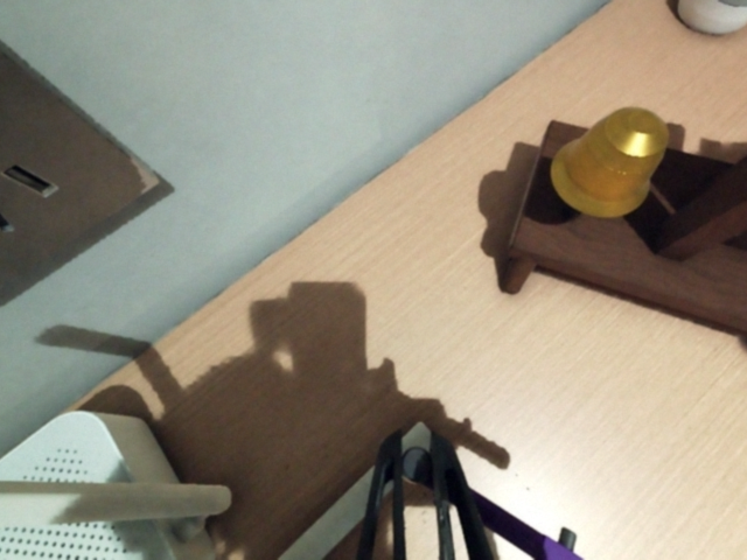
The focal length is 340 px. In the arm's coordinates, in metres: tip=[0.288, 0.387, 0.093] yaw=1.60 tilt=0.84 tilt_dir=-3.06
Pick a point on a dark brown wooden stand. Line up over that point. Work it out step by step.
Dark brown wooden stand: at (600, 187)
Spot straight below the gripper: (417, 425)
Error right in the picture ≈ 0.079 m
Error up in the picture ≈ 0.098 m
Picture right, in the arm's axes = (cos(yaw), sin(yaw)) = (cos(1.60), sin(1.60)) = (-0.029, 1.000)
Picture up, in the arm's axes = (-sin(yaw), cos(yaw)) = (-1.000, -0.029)
Move = error right × picture right + error up × picture up = 0.079 × (-0.029, 1.000) + 0.098 × (-1.000, -0.029) = (-0.100, 0.076) m
Goal = tip + move = (0.288, 0.387) + (-0.100, 0.076) = (0.188, 0.463) m
Length of the move = √((-0.100)² + 0.076²) = 0.126 m
Lined up before moving (within 0.02 m)? 0.126 ≥ 0.02, so no
